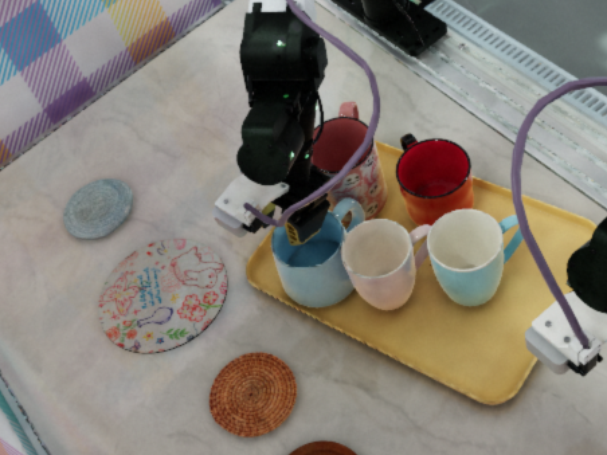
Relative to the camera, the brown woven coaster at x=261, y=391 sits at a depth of 112 cm.
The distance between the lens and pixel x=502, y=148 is 125 cm.
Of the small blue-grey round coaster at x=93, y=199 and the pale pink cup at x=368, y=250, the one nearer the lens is the pale pink cup.
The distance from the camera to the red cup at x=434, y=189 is 122 cm.
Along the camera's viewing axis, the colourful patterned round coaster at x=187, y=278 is 124 cm out.
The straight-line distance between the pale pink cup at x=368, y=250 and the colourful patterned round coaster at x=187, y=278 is 26 cm.
